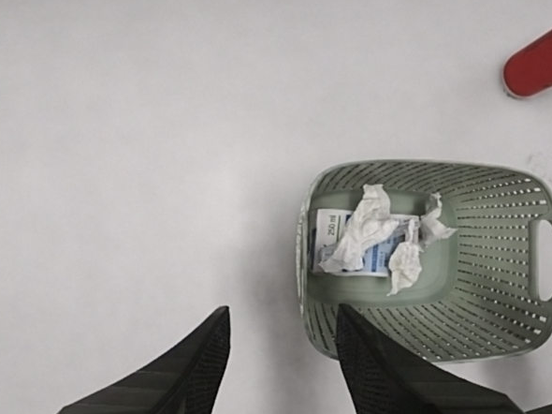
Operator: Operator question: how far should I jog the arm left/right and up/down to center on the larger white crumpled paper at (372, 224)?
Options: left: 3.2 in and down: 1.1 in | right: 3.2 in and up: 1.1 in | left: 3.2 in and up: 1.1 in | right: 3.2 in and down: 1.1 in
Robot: right: 3.2 in and up: 1.1 in
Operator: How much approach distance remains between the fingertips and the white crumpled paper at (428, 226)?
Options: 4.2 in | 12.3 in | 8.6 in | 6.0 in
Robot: 4.2 in
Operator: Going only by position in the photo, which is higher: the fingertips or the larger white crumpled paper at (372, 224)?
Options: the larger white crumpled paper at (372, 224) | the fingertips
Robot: the larger white crumpled paper at (372, 224)
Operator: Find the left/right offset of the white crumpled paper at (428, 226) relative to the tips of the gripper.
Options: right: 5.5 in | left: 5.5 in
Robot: right: 5.5 in
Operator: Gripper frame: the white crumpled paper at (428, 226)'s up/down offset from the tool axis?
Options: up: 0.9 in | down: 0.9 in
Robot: up: 0.9 in
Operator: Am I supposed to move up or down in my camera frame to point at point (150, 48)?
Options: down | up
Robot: up
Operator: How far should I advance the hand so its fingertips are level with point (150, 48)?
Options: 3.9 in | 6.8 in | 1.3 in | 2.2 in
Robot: 6.8 in
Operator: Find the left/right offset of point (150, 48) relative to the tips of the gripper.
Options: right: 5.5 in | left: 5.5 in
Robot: left: 5.5 in
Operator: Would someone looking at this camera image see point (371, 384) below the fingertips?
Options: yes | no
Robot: yes
